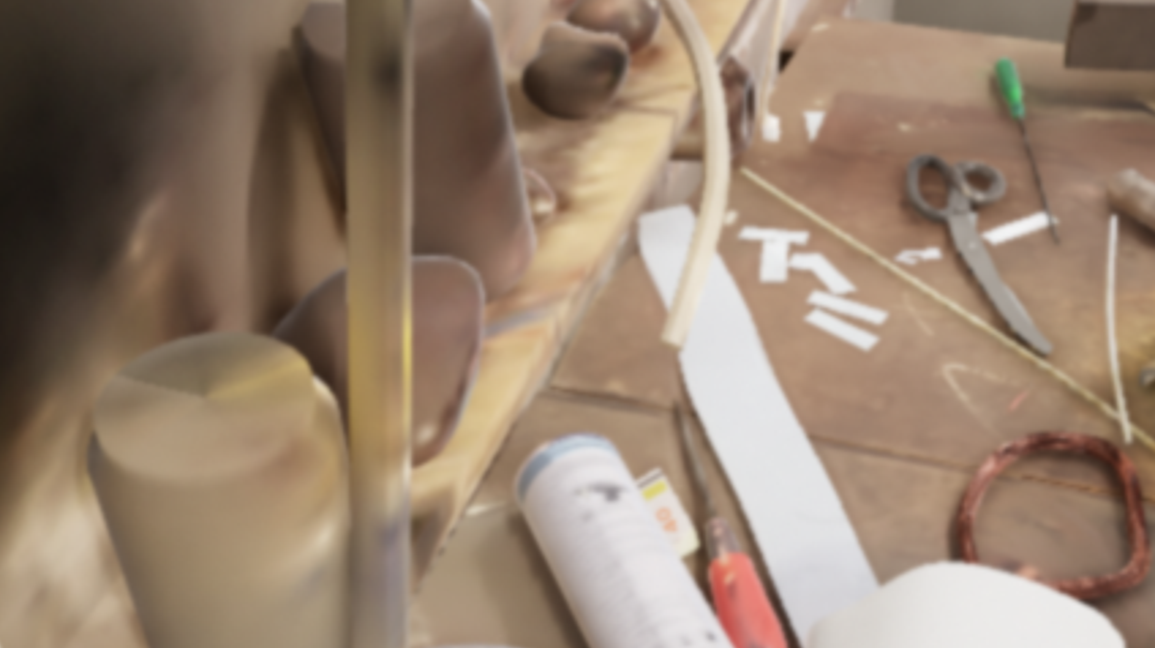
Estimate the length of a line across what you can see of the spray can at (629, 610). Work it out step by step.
Physical size ≈ 6.5 cm
Endpoints: (583, 635), (691, 578)
Size in pixels = √((691 − 583)² + (635 − 578)²) = 122 px
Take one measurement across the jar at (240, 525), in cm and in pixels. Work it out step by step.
Physical size ≈ 7.4 cm
Endpoints: (106, 530), (348, 521)
Size in pixels = √((348 − 106)² + (530 − 521)²) = 242 px
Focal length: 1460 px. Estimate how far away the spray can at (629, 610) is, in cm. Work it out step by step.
Depth = focal length × physical size / size in pixels = 1460 × 6.5 / 122 = 77.8 cm
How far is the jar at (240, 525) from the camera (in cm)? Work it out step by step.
Depth = focal length × physical size / size in pixels = 1460 × 7.4 / 242 = 44.6 cm
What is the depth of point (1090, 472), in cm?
89.4
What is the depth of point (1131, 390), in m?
0.951
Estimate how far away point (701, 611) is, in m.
0.747
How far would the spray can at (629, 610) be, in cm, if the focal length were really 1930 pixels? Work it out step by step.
Depth = focal length × physical size / size in pixels = 1930 × 6.5 / 122 = 102.8 cm
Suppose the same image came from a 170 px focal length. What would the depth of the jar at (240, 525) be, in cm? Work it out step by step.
Depth = focal length × physical size / size in pixels = 170 × 7.4 / 242 = 5.2 cm
